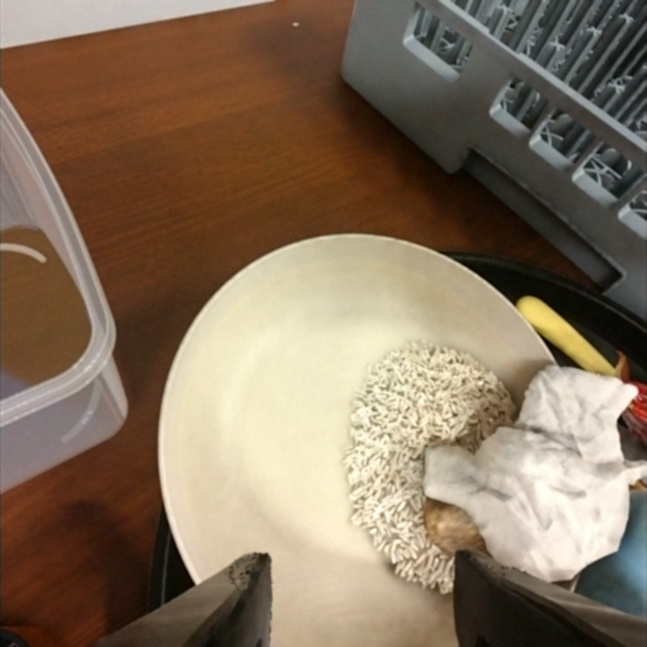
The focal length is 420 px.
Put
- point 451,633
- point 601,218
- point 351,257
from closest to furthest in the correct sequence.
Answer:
point 451,633 < point 351,257 < point 601,218

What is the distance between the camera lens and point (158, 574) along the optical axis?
0.178 m

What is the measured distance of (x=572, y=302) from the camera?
0.301m

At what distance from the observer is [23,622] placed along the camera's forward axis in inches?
7.20

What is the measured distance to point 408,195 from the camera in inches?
13.68

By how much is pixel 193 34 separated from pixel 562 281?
1.324 feet

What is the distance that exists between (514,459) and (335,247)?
136 millimetres

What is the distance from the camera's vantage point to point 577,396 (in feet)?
0.684

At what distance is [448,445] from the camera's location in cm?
22.1

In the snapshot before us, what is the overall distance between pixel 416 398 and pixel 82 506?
179 millimetres

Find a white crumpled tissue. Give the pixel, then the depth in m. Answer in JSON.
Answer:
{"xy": [531, 473], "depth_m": 0.179}

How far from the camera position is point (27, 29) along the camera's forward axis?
35.7 cm

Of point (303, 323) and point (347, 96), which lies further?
point (347, 96)

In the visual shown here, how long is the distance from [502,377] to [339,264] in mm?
119

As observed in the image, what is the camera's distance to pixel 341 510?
0.211 metres

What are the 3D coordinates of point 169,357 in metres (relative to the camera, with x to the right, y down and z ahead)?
(-0.091, 0.020, 0.250)

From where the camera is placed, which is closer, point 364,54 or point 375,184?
point 375,184

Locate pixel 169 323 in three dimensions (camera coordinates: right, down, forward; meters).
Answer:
(-0.095, 0.000, 0.260)
